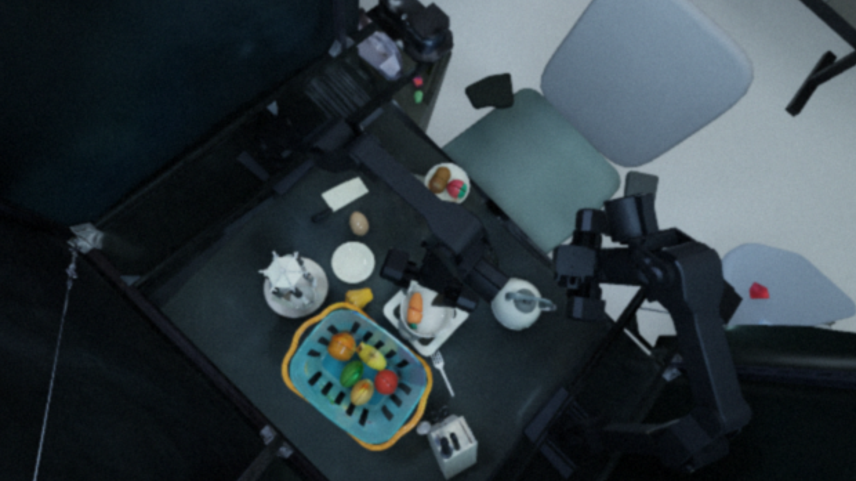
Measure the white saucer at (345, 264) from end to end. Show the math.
Actual size ≈ 9.8 cm
Edges: (352, 241), (352, 283)
Size in pixels = 283 - 241 = 42 px
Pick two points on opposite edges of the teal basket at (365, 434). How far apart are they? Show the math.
Actual size ≈ 28.6 cm
Edges: (299, 328), (416, 422)
Size in pixels = sqrt((416 - 299)^2 + (422 - 328)^2) = 150 px
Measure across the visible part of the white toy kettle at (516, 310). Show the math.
Actual size ≈ 11.7 cm
Edges: (504, 326), (536, 288)
Size in pixels = sqrt((536 - 504)^2 + (326 - 288)^2) = 50 px
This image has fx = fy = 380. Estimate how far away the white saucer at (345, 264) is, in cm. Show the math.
Depth = focal length * actual size / size in pixels = 380 * 9.8 / 42 = 88.7 cm
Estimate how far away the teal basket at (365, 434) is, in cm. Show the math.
Depth = focal length * actual size / size in pixels = 380 * 28.6 / 150 = 72.5 cm
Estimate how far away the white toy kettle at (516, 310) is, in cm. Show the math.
Depth = focal length * actual size / size in pixels = 380 * 11.7 / 50 = 88.9 cm
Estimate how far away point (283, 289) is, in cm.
83.5
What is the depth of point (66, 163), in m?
0.677
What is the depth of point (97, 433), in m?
0.416
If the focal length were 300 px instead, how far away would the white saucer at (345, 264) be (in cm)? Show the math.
Depth = focal length * actual size / size in pixels = 300 * 9.8 / 42 = 70.0 cm
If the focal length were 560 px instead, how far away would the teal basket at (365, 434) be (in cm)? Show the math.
Depth = focal length * actual size / size in pixels = 560 * 28.6 / 150 = 106.8 cm
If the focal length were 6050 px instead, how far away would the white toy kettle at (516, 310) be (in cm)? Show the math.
Depth = focal length * actual size / size in pixels = 6050 * 11.7 / 50 = 1415.7 cm
